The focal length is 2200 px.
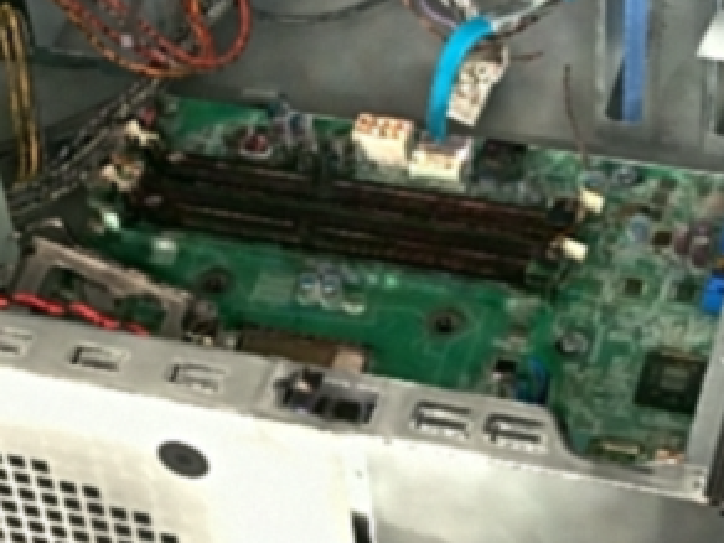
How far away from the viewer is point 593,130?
738 mm

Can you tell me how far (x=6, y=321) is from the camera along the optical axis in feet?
1.55

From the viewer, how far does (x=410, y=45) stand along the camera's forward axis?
0.77 metres

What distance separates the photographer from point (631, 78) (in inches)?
28.33

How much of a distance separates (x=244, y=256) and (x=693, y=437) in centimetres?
27.4

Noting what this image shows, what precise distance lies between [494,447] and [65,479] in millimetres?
107

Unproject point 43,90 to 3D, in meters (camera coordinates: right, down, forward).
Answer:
(-0.112, -0.064, 0.773)

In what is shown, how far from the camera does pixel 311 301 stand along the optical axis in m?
0.68

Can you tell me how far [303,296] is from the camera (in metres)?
0.68

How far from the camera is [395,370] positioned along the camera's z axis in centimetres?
66.2

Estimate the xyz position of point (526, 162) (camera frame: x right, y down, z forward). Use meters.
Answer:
(0.053, -0.035, 0.707)

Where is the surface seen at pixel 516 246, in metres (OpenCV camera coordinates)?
(0.048, -0.008, 0.686)

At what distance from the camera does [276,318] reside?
680 millimetres

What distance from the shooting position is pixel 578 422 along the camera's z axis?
0.64m
